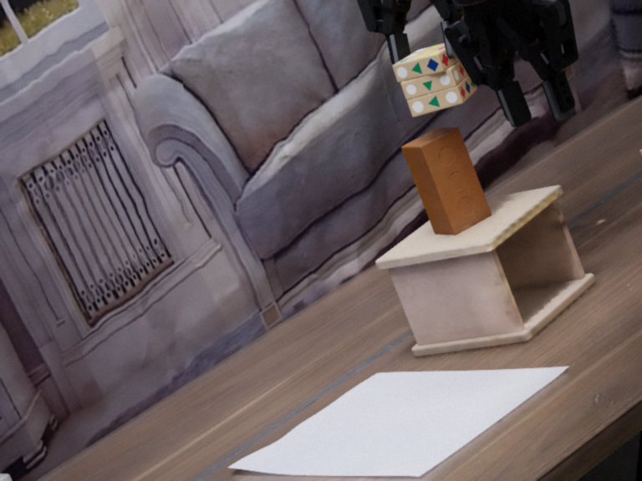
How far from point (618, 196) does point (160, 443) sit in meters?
0.629

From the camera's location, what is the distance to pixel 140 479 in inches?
93.58

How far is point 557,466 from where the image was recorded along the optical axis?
6.483ft

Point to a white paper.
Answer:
[393,417]

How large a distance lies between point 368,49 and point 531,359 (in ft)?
2.258

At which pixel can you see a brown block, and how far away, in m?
[450,208], 2.361 m

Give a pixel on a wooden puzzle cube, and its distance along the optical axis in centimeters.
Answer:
(429, 93), 232.5 centimeters

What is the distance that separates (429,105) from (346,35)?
0.494m

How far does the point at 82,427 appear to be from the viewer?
8.410 feet

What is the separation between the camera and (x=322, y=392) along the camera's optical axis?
95.45 inches

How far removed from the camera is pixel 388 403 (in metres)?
2.300

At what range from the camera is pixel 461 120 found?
117.36 inches

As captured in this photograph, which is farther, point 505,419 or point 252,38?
point 252,38

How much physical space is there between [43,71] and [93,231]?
18.5cm

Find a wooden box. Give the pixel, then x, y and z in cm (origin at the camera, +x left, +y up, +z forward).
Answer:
(457, 284), at (-13.8, -4.4, 234.6)

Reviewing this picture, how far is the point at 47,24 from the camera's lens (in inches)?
100.25

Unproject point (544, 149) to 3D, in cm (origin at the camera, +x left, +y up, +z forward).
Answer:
(-29.4, 11.9, 305.6)

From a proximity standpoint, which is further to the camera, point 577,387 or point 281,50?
point 281,50

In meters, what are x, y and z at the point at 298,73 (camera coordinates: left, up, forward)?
(0.026, 0.198, 2.754)

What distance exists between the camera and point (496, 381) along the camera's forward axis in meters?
2.237

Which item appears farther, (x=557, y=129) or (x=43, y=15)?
(x=557, y=129)
